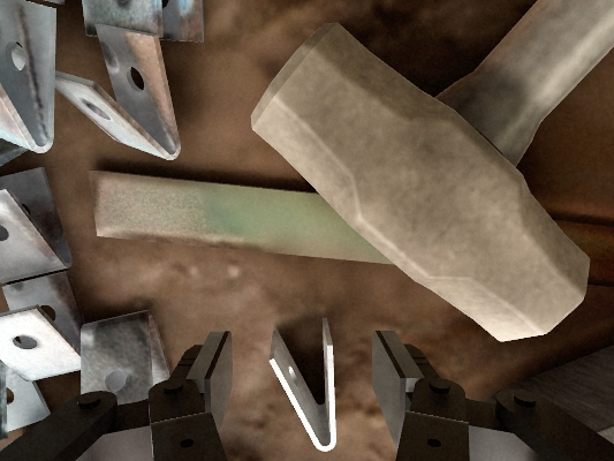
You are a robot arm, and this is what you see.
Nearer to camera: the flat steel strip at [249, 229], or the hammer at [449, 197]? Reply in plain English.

That would be the hammer.

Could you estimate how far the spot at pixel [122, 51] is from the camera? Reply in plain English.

Roughly 144 mm.

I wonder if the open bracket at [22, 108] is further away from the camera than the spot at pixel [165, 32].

Nope

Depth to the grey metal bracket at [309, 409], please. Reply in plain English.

Estimated at 174 mm.

